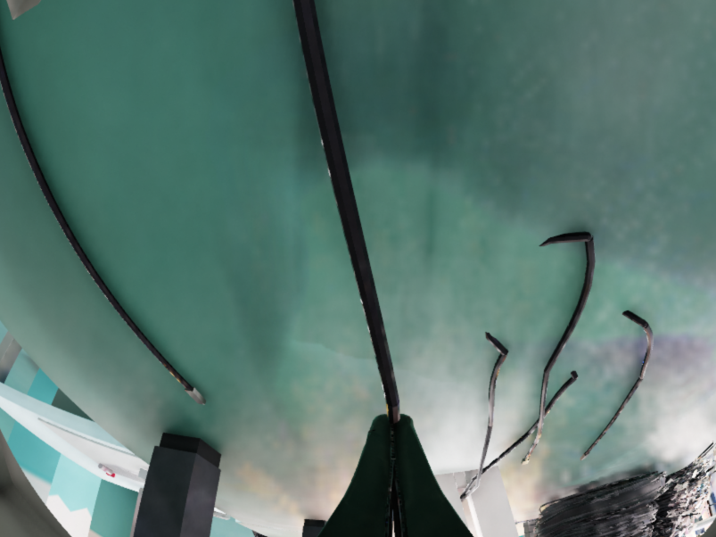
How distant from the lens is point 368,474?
2.68 inches

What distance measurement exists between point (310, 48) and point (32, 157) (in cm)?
11.4

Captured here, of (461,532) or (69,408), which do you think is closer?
(461,532)

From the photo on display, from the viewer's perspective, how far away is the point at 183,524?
19.8 cm

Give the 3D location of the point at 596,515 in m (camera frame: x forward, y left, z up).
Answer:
(0.364, -0.347, -0.373)

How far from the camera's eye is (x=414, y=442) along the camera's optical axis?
0.259 ft

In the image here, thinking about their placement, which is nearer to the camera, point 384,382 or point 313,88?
point 313,88

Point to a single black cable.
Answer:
(349, 204)

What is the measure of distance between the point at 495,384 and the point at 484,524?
7.04 inches

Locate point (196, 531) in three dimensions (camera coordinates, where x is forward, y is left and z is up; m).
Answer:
(0.210, 0.131, -0.203)

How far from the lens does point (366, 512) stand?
56mm

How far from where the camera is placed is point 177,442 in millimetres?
251

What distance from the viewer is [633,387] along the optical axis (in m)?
0.173

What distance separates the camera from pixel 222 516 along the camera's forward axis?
55.3 cm

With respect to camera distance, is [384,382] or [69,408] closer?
[384,382]

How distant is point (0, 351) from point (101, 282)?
84.6cm

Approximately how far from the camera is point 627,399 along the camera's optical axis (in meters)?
0.183
